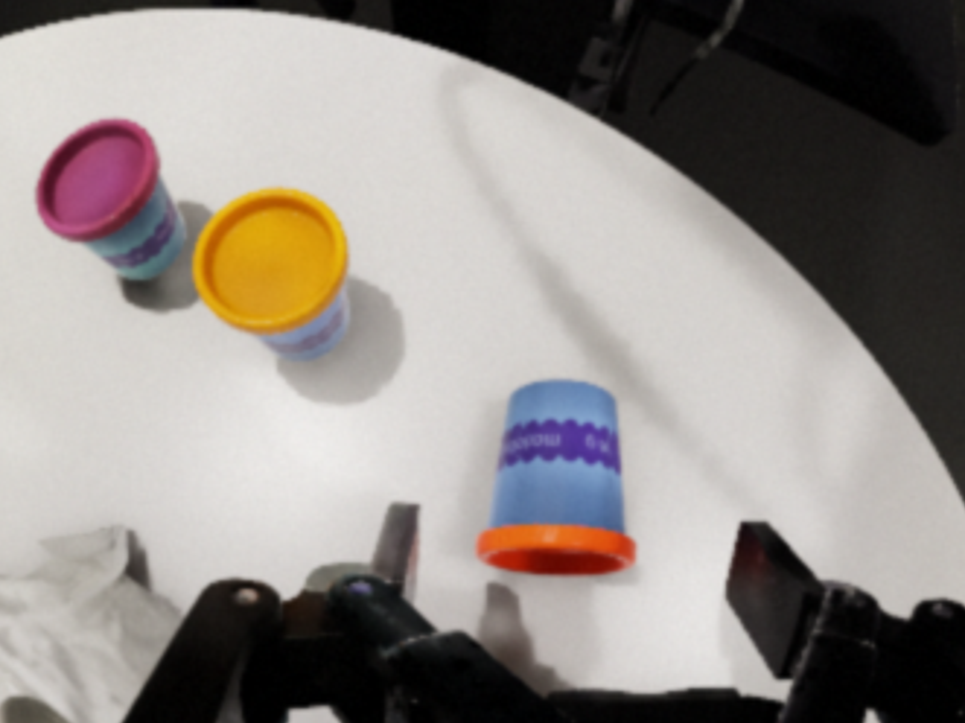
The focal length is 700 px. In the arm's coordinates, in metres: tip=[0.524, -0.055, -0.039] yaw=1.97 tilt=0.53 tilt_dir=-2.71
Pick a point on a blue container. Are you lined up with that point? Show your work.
Blue container: pixel (555, 432)
Going straight down, the gripper lands at: (561, 538)
Offset right in the image ≈ -0.002 m
Offset up in the image ≈ 0.032 m
Image right, in the arm's axes = (cos(yaw), sin(yaw)) = (cos(1.97), sin(1.97)) = (-0.389, 0.921)
Image up, in the arm's axes = (-sin(yaw), cos(yaw)) = (-0.921, -0.389)
Move = offset right × image right + offset up × image up = -0.002 × (-0.389, 0.921) + 0.032 × (-0.921, -0.389) = (-0.029, -0.014) m
Goal = tip + move = (0.524, -0.055) + (-0.029, -0.014) = (0.495, -0.069) m
Distance to move = √((-0.029)² + (-0.014)²) = 0.032 m
Lined up (within 0.02 m)? 0.032 ≥ 0.02, so no
